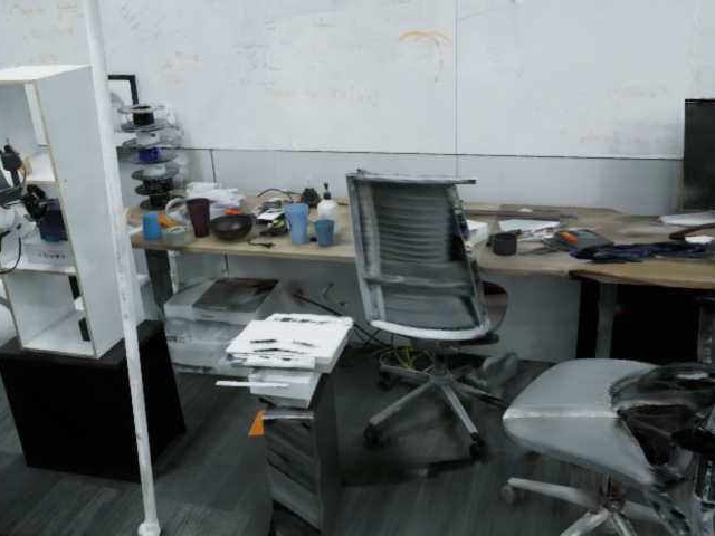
The office chair at column 655, row 411 is at a depth of 1.94 metres.
The filament spool at column 140, row 117 is at a depth of 3.02 metres.
Pixel column 520, row 476 is at a depth of 2.51 metres.
The dark grey upright box at column 294, row 494 is at a depth of 2.15 metres.
